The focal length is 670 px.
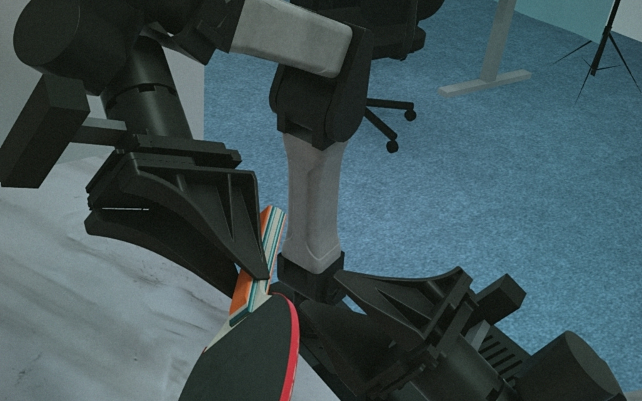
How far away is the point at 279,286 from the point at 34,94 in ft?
2.179

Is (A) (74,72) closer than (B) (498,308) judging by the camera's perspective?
Yes

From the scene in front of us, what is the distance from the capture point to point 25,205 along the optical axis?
115.0 cm

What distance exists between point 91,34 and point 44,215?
76.9 centimetres

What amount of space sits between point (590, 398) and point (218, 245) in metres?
0.292

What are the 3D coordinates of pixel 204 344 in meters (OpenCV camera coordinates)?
(-0.161, 0.199, 0.925)

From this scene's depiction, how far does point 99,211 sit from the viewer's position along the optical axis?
46.2 centimetres

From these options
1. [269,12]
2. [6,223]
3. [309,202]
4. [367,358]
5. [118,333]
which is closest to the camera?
[367,358]

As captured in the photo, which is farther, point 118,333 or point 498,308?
point 118,333

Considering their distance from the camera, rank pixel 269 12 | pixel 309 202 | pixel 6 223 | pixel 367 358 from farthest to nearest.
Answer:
pixel 6 223, pixel 309 202, pixel 269 12, pixel 367 358

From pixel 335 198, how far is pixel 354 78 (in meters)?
0.178

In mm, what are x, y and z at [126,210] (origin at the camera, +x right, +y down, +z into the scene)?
(-138, 7, 477)

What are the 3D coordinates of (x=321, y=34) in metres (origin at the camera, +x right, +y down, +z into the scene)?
(0.000, -0.162, 0.658)

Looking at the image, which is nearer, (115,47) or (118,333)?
(115,47)

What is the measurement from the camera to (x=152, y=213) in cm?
49.1

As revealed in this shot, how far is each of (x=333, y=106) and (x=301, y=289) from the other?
0.289 meters

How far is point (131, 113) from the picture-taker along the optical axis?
1.575ft

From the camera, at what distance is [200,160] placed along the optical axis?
499mm

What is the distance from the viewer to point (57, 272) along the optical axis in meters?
1.016

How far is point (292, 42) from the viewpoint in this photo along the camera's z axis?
628mm

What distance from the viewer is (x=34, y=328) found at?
0.917 metres

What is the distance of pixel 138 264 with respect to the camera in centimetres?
105.1

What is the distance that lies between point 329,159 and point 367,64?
4.61 inches
